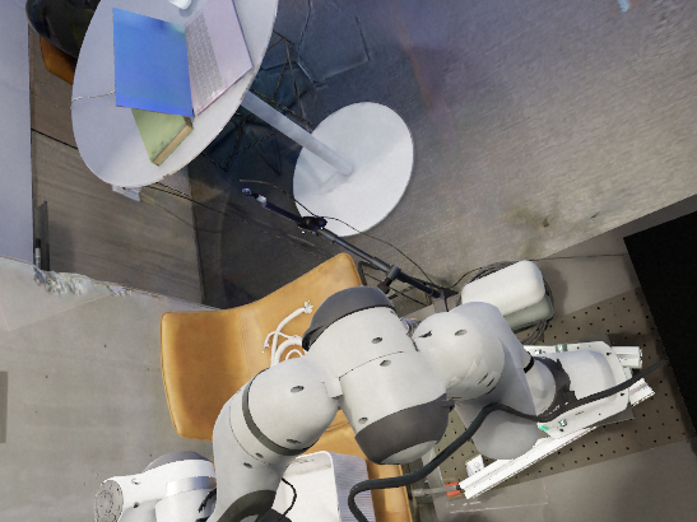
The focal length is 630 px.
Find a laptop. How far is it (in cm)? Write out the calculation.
Location: (173, 68)
Edges: (113, 61), (250, 57)
Apparent size = √((250 − 113)² + (61 − 57)²) = 137 px
True size ≈ 35.6 cm
Distance from the camera = focal length × true size ÷ apparent size = 630 × 35.6 ÷ 137 = 163.7 cm
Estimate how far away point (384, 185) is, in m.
2.528
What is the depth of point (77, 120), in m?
2.041
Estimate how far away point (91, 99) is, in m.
2.012
